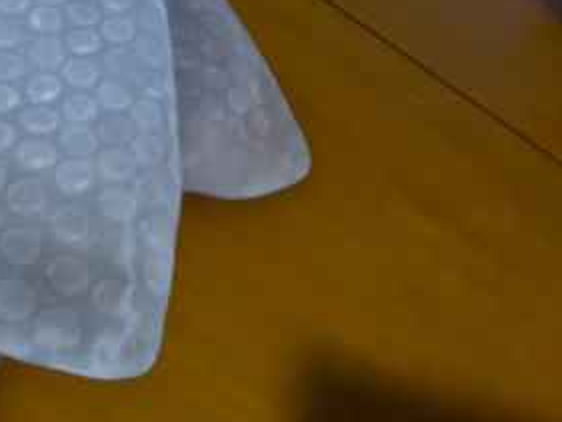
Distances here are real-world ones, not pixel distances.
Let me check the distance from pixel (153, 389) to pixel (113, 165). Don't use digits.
seven centimetres
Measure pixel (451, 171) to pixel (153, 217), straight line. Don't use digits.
sixteen centimetres
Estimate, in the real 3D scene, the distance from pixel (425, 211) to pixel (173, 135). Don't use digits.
thirteen centimetres
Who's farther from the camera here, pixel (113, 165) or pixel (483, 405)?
pixel (483, 405)
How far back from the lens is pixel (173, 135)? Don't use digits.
eleven centimetres
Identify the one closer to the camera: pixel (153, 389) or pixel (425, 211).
pixel (153, 389)
